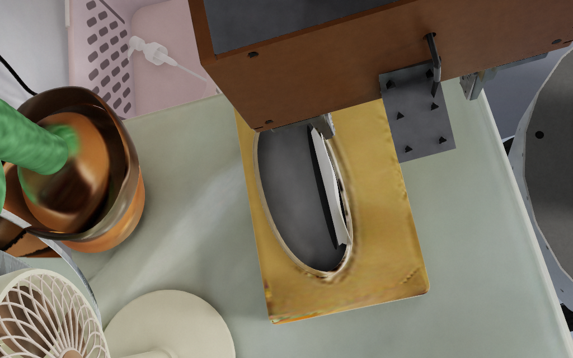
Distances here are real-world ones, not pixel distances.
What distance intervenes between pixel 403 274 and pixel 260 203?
4.56 inches

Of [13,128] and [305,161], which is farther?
[305,161]

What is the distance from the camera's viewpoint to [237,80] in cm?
23.0

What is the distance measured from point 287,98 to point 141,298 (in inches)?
12.43

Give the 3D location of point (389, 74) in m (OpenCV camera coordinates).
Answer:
(0.045, -0.045, 0.253)

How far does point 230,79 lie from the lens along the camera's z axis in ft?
0.747

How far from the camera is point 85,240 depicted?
0.471 m

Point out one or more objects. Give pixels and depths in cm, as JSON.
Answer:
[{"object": "black cable", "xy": [13, 72], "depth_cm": 47.1}]

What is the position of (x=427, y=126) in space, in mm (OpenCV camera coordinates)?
(65, -24, 269)

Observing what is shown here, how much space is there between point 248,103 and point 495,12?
0.106 meters

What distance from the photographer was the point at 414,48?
9.34 inches

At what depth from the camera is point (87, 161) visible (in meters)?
0.426

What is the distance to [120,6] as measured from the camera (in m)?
0.749

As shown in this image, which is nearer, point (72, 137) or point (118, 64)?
point (72, 137)

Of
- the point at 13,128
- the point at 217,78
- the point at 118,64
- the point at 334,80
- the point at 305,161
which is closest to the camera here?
the point at 217,78

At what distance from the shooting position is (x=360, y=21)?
20.6 cm

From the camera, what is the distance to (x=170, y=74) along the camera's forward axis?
2.434 ft

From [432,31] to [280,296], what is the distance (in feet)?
0.803
